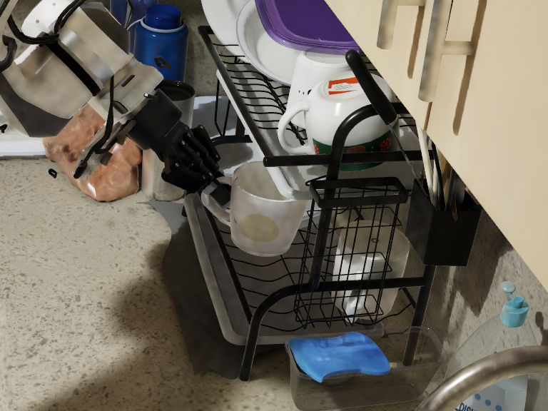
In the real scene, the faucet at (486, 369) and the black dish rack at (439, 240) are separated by 0.3 m, point to point.
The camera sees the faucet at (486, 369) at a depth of 1.0 m.
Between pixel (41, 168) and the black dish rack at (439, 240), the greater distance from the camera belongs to pixel (41, 168).
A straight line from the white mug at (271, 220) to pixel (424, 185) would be 0.2 m long.
